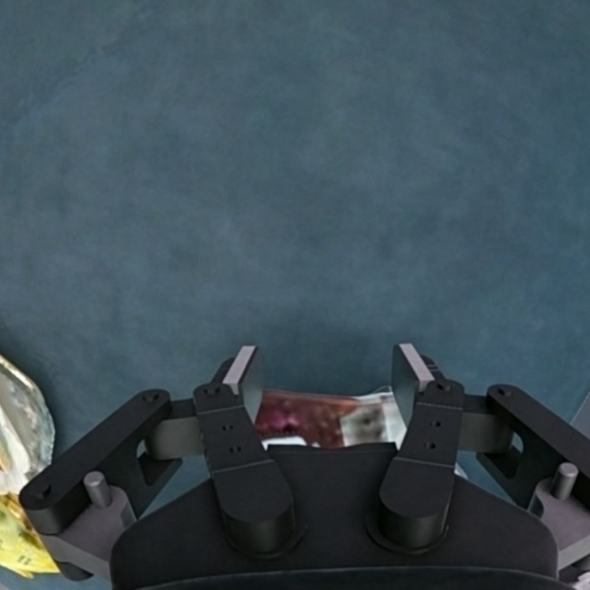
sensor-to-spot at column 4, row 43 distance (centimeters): 14.0
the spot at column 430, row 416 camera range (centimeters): 8.2
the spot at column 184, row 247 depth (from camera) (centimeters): 17.6
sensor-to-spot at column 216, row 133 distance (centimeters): 15.7
